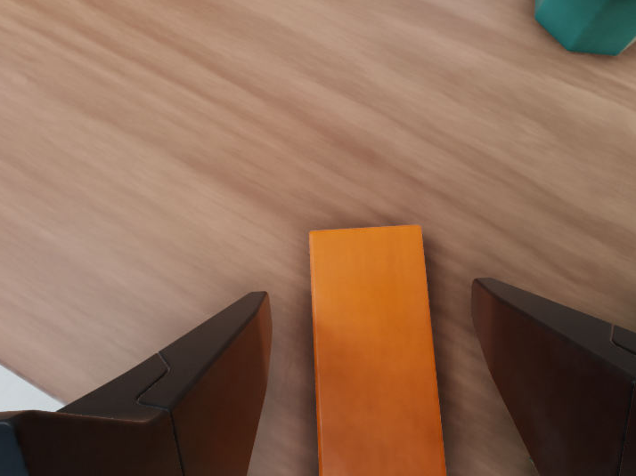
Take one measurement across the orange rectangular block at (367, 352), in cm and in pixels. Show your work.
Actual size ≈ 2.7 cm
Opposite edges: (314, 355), (433, 350)
Size in pixels = √((433 - 314)² + (355 - 350)²) = 119 px
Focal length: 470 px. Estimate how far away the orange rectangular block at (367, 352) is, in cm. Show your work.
Depth = focal length × actual size / size in pixels = 470 × 2.7 / 119 = 10.7 cm
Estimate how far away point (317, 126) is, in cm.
13.7
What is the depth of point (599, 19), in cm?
12.6
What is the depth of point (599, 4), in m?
0.12
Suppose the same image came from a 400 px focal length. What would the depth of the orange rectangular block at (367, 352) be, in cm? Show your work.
Depth = focal length × actual size / size in pixels = 400 × 2.7 / 119 = 9.1 cm
